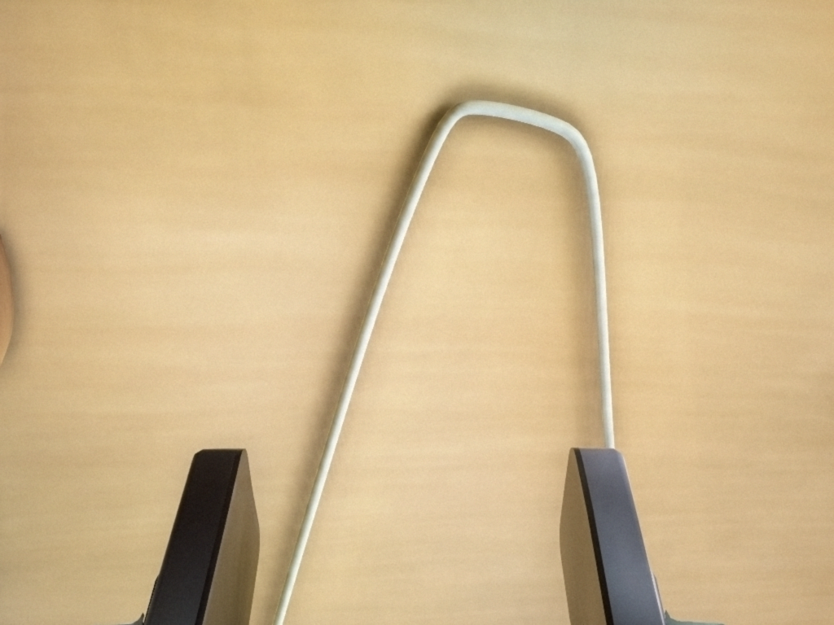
do i go right to grab the spot at 669,401? True or false?
Answer: True
Left of the end effector or right of it, where's the spot at 92,290?
Answer: Left, no doubt.
from the fingertips, is the spot at 647,320 under 100 mm away
True or false?
Answer: True
19 mm forward along the gripper axis — would that still leave it short of the spot at 669,401? True or false?
Answer: True
Along the approach direction, how far must the gripper still advance to reach the spot at 92,290? Measure in millimetres.
Answer: Approximately 32 mm.
